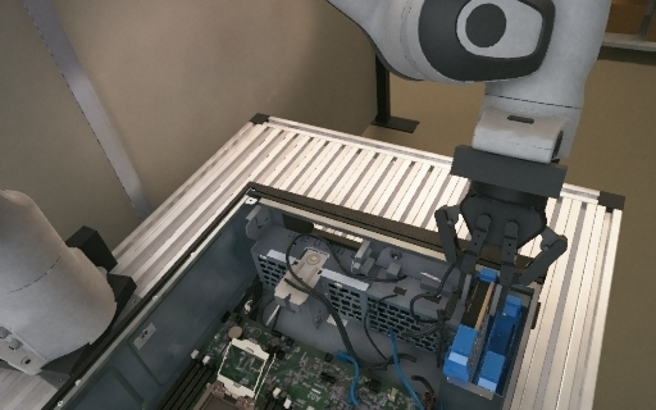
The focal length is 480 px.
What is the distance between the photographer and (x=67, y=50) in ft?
3.003

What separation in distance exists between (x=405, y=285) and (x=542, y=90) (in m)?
0.316

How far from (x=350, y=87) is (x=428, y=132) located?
0.534 meters

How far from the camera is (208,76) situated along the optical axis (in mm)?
1281

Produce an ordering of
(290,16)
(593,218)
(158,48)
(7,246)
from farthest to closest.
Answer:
1. (290,16)
2. (158,48)
3. (593,218)
4. (7,246)

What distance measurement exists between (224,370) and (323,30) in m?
1.400

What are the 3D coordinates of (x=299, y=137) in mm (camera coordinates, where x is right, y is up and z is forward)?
(-65, 152, 1077)

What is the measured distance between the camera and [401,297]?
2.037 ft

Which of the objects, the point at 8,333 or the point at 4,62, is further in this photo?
the point at 4,62

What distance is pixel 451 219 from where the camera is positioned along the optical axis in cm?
50.1

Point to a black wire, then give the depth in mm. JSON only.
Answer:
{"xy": [402, 333], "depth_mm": 473}

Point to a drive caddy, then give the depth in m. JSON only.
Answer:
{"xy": [474, 331], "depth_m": 0.462}

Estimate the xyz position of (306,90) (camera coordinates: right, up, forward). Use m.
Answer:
(-0.078, 0.423, 1.759)

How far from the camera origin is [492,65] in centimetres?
38.1

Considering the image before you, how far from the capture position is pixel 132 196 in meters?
1.155

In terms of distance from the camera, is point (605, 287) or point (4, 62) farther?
point (4, 62)

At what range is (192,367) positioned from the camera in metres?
0.666

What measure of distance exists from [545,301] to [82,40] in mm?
963

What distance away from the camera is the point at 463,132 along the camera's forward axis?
2366 mm
